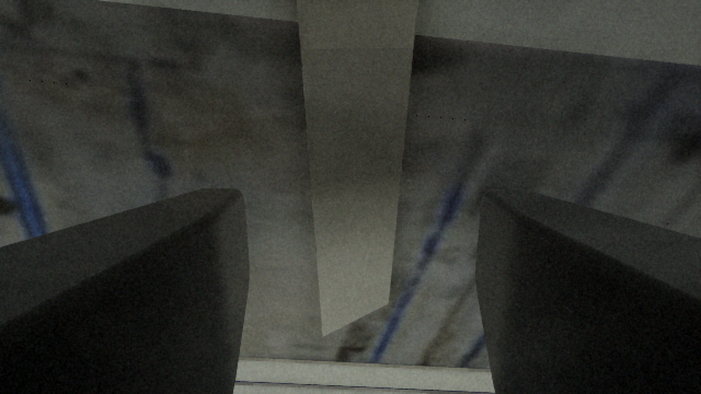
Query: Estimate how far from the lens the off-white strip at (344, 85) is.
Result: ~67 mm
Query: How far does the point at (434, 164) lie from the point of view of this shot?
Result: ~81 mm
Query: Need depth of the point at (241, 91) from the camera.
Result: ~71 mm
